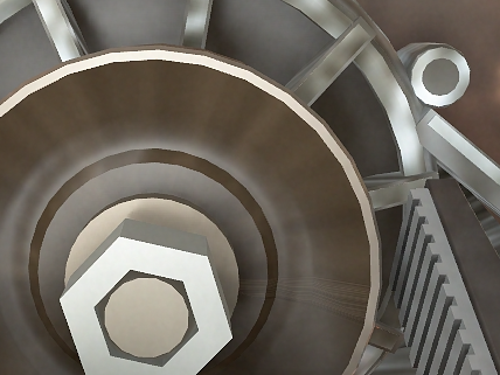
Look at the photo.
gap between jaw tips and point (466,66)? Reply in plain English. About 2.8 in.
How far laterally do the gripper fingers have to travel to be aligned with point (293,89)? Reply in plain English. 1.0 in to the right, more or less.
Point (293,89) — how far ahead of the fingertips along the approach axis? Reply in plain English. Still 0.7 in.
